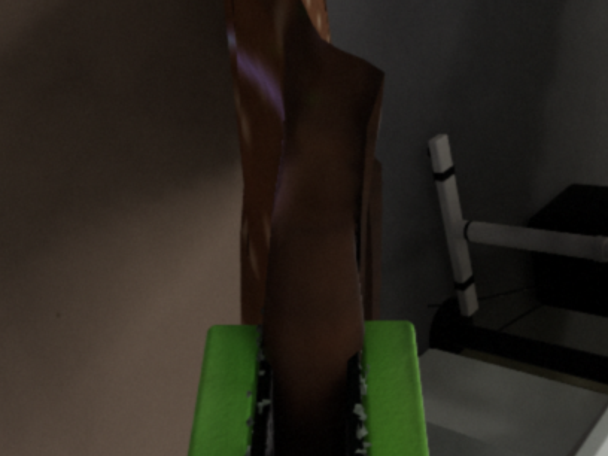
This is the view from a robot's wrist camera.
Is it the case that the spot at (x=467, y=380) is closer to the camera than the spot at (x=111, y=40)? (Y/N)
N
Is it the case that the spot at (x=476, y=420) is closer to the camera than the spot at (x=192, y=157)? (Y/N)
N
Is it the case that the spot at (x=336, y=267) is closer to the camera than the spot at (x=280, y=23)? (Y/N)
Y
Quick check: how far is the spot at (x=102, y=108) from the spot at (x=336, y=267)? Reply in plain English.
~303 millimetres
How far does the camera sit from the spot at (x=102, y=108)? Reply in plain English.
372 millimetres, roughly.
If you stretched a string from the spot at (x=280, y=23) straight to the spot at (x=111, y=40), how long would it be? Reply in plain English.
approx 269 millimetres
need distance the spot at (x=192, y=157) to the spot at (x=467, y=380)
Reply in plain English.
1687 millimetres
